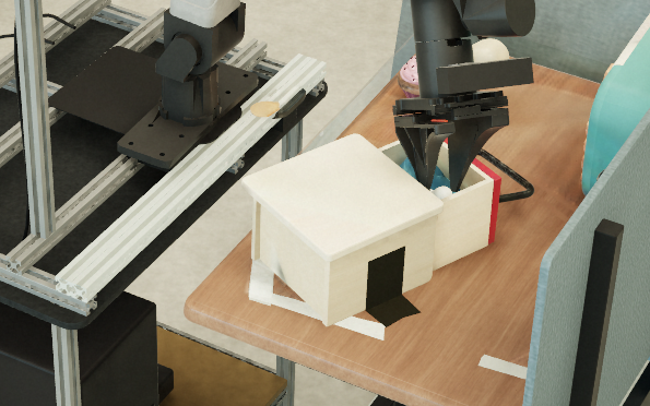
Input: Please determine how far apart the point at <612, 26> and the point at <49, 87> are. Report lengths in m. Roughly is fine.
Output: 0.7 m.
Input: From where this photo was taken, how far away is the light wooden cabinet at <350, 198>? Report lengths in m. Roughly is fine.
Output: 2.0 m.
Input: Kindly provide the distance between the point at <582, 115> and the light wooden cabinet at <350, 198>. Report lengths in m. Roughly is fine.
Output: 0.4 m.
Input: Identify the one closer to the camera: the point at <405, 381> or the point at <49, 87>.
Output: The point at <405, 381>.
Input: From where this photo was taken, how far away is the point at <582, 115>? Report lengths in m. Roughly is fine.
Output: 2.3 m.
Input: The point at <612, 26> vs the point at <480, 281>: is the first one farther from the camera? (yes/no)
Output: Yes.
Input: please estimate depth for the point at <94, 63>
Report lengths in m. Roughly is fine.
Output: 2.3 m.
